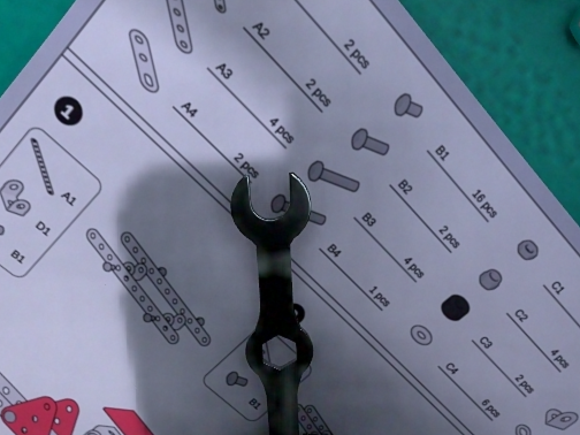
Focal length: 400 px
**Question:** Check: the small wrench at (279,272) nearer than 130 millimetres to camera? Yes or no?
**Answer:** Yes.

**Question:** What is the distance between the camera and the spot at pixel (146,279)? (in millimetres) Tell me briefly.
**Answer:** 76 millimetres or so.

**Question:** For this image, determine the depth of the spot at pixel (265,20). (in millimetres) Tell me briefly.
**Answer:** It's about 65 millimetres away.

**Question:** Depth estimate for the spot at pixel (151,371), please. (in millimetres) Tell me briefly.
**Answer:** 81 millimetres, roughly.

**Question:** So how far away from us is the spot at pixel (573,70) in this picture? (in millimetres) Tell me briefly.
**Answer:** It's 71 millimetres away.

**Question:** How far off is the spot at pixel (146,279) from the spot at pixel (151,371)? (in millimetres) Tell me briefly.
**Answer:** The distance is about 20 millimetres.

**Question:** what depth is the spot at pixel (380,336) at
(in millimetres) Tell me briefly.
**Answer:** Its depth is about 82 millimetres.

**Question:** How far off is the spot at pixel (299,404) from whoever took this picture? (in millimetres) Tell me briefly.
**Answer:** That's 84 millimetres.

